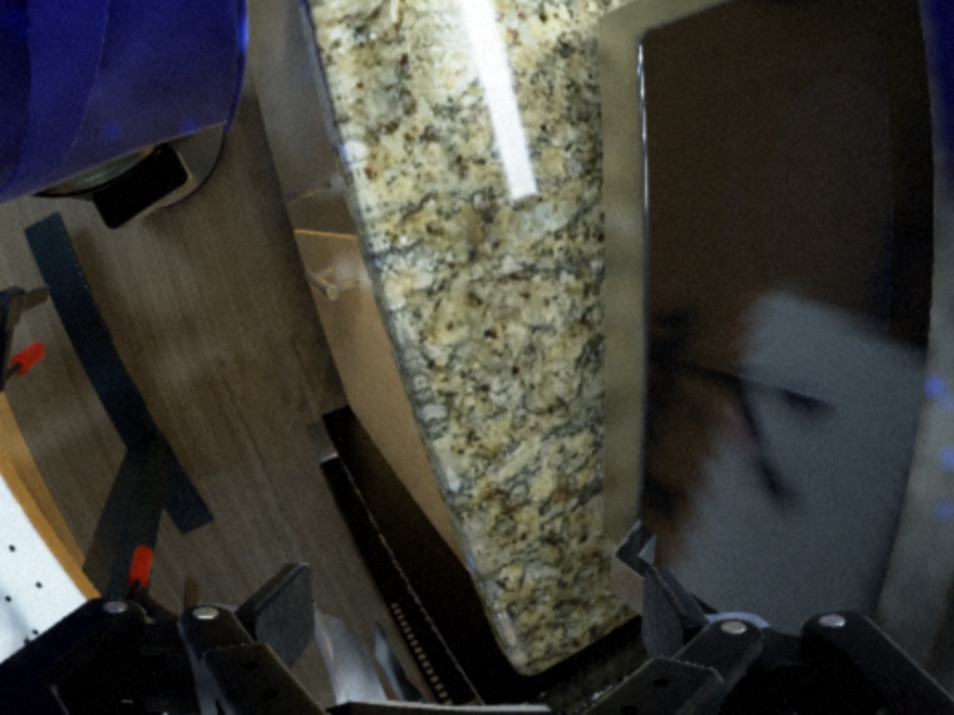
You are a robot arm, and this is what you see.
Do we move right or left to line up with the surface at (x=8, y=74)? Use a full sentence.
To center on the surface at (x=8, y=74), the arm must translate left.
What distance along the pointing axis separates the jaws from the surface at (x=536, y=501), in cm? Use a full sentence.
The approach-axis offset between the TCP and the surface at (x=536, y=501) is 28.2 cm.
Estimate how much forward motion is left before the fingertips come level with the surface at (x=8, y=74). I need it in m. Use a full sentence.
Along the gripper's pointing direction, the surface at (x=8, y=74) lies ahead of the fingertips by 0.037 m.
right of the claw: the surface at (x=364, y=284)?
no
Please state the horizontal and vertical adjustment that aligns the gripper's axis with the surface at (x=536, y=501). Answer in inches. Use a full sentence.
The alignment correction needed for the surface at (x=536, y=501) in gripper coordinates is 1.1 in to the right and 1.9 in down.
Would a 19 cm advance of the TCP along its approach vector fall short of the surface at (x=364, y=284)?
yes
